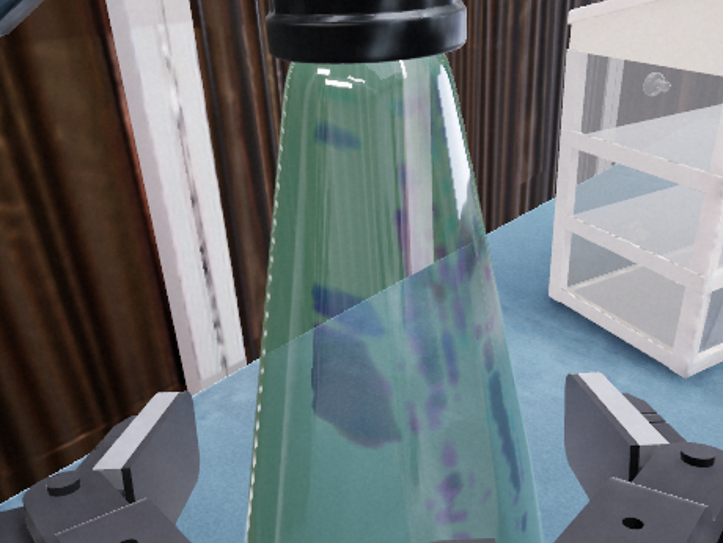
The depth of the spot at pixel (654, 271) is 418 mm.
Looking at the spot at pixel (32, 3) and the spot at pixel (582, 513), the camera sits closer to the spot at pixel (582, 513).
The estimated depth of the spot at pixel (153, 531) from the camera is 81 mm.
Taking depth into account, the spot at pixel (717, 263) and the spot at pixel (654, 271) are 42 mm apart.
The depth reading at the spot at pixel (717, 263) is 382 mm.
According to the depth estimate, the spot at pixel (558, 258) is 501 mm from the camera.
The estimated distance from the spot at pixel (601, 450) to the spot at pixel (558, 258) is 397 mm.
